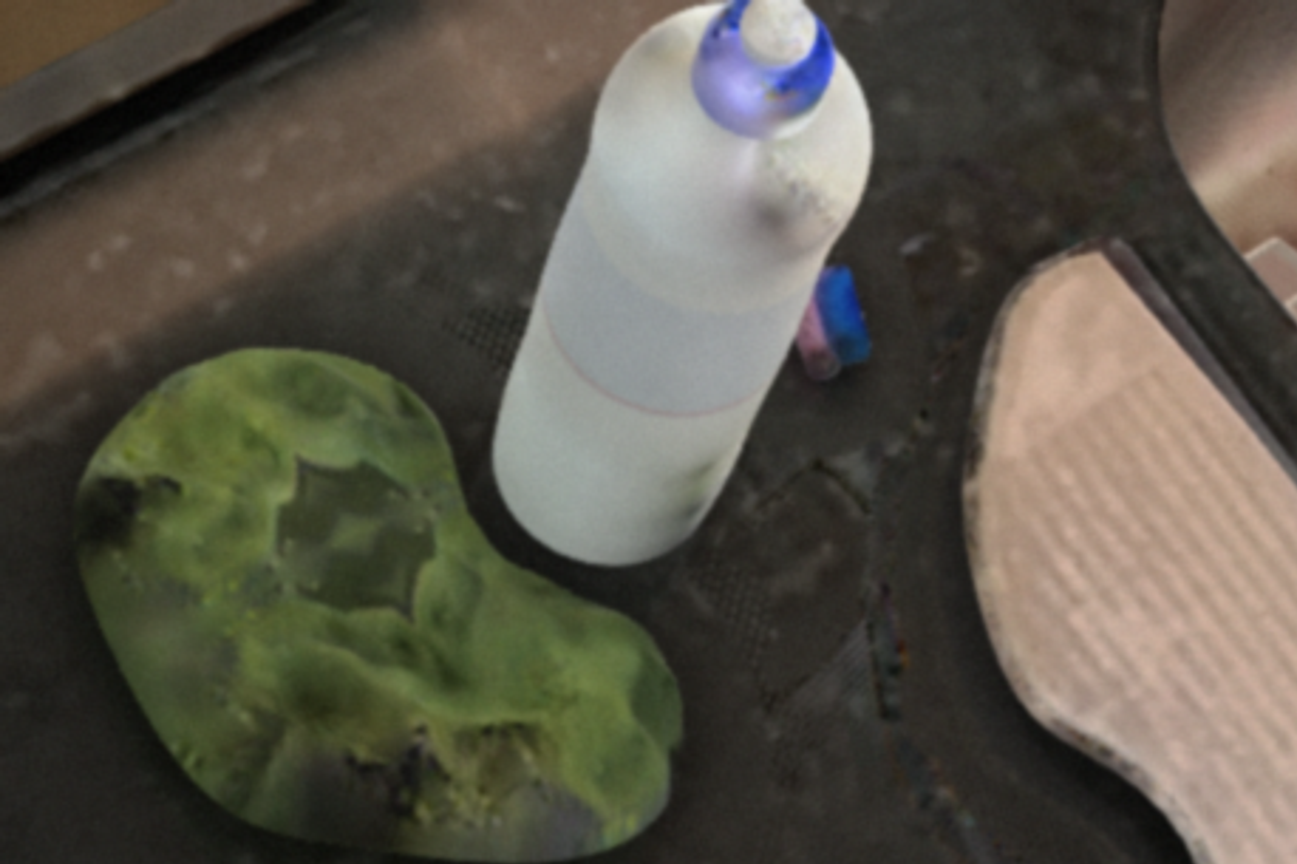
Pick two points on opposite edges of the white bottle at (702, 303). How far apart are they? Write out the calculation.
Physical size ≈ 6.1 cm
Endpoints: (552, 242), (792, 340)
Size in the image = √((792 − 552)² + (340 − 242)²) = 259 px
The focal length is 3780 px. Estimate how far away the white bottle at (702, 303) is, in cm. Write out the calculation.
Distance from the camera = focal length × physical size / size in the image = 3780 × 6.1 / 259 = 89.0 cm
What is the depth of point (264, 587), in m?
0.94
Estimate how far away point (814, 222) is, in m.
0.84
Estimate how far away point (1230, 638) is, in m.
1.01
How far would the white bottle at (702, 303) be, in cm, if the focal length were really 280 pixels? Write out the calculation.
Distance from the camera = focal length × physical size / size in the image = 280 × 6.1 / 259 = 6.6 cm
